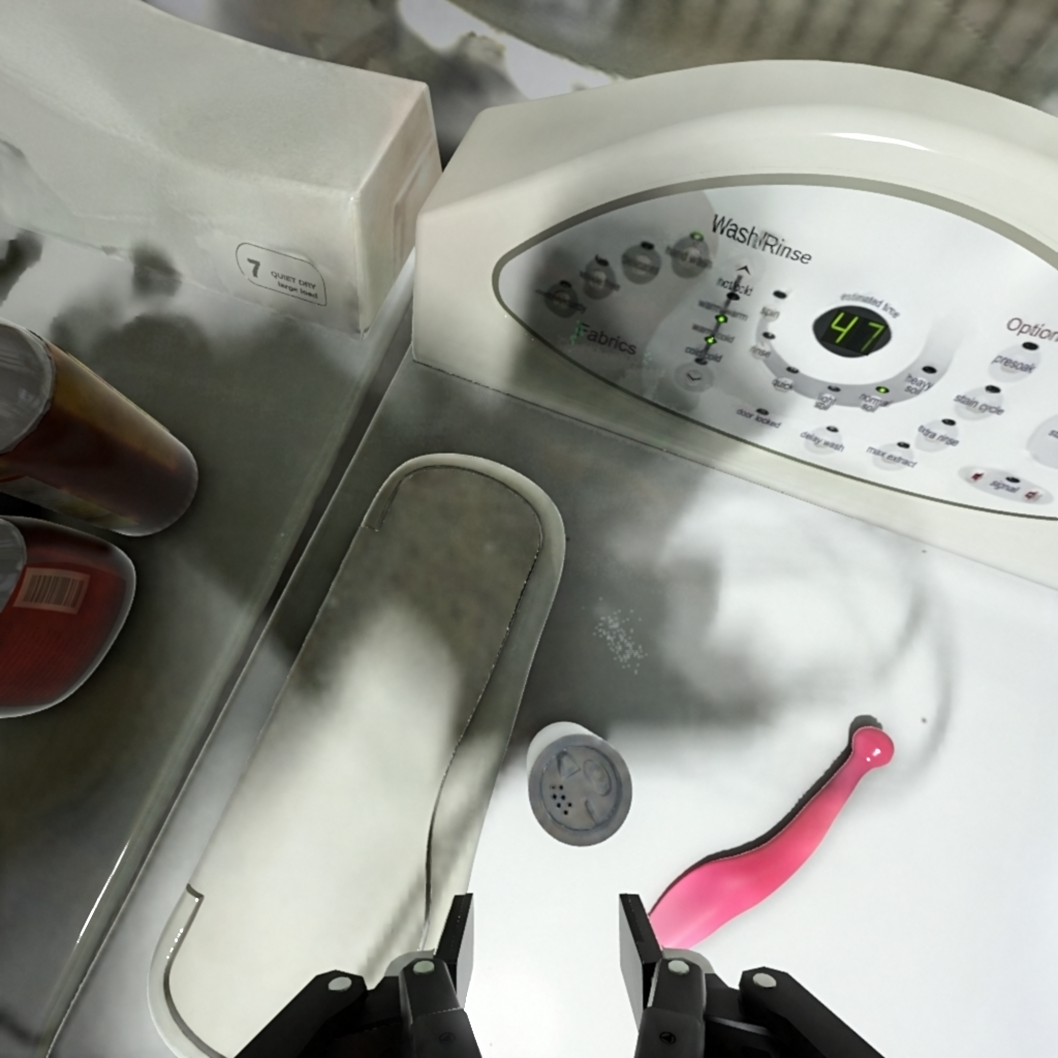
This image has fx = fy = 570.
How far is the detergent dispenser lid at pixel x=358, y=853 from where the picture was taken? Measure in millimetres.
281
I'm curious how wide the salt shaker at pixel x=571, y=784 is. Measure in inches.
1.6
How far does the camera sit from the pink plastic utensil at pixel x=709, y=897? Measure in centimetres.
28.5
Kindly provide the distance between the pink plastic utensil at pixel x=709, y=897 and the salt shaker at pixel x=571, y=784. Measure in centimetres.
12.6
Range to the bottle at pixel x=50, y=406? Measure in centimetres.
23.8
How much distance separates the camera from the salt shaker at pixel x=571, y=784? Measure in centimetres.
22.5
